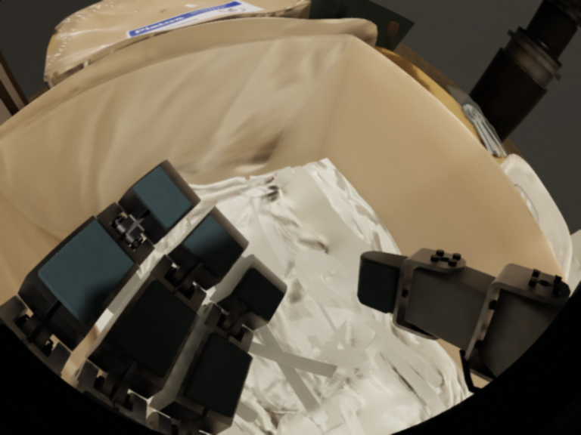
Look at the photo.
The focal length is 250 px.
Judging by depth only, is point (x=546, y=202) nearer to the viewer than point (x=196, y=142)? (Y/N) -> N
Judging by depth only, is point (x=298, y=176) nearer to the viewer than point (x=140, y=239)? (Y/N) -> N
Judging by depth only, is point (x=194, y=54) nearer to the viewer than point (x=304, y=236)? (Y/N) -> Y
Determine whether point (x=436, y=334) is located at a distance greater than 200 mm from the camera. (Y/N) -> N
